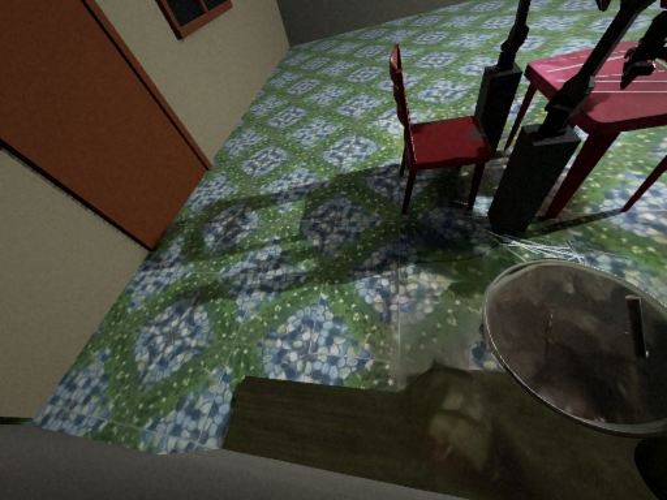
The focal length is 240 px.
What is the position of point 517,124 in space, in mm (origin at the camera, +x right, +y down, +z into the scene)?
(1135, -774, 1485)

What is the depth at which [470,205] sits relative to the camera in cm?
134.8

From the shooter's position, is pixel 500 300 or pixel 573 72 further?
pixel 573 72

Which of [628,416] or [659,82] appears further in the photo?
[659,82]

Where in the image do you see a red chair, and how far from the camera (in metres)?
[454,137], 1.244 metres

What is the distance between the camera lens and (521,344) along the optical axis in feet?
2.718

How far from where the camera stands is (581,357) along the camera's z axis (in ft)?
2.496

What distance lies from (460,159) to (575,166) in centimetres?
45.8

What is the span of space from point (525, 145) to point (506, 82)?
56.7 cm

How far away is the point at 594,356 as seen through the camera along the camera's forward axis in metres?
0.753

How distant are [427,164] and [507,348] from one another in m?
0.845

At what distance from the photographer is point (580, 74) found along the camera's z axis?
0.767 m

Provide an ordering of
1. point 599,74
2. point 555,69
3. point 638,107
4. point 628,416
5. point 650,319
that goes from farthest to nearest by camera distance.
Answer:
point 555,69, point 599,74, point 638,107, point 650,319, point 628,416

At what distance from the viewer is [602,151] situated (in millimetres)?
954

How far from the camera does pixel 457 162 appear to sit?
45.30 inches

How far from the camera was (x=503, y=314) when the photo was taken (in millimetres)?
896

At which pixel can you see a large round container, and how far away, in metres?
[568, 323], 0.828 metres

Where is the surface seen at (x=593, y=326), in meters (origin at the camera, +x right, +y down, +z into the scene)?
(0.866, 0.254, 0.804)

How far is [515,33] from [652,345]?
1.358 m
